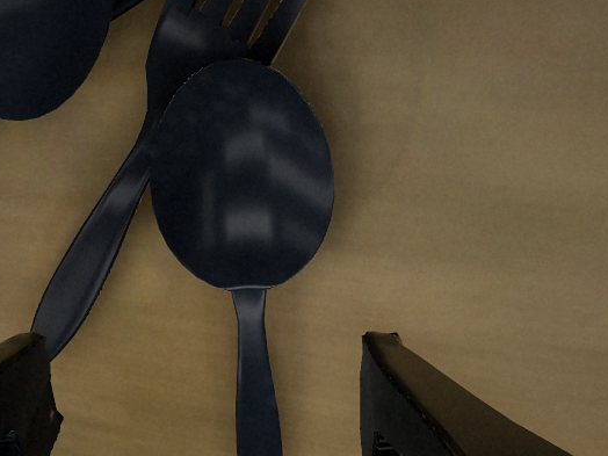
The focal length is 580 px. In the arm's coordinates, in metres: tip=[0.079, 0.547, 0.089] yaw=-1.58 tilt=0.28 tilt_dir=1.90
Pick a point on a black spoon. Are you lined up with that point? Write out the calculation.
Black spoon: at (263, 147)
Spot straight below the gripper: (279, 218)
Gap right in the image ≈ -0.003 m
Gap up in the image ≈ 0.016 m
Image right, in the arm's axes = (cos(yaw), sin(yaw)) = (cos(-1.58), sin(-1.58)) = (-0.009, -1.000)
Image up, in the arm's axes = (-sin(yaw), cos(yaw)) = (1.000, -0.009)
Move = gap right · image right + gap up · image up = -0.003 · (-0.009, -1.000) + 0.016 · (1.000, -0.009) = (0.016, 0.003) m
New position = tip + move = (0.079, 0.547) + (0.016, 0.003) = (0.095, 0.550) m
Length of the move = √(0.016² + 0.003²) = 0.016 m
Lined up (within 0.02 m)? 0.016 < 0.02, so yes
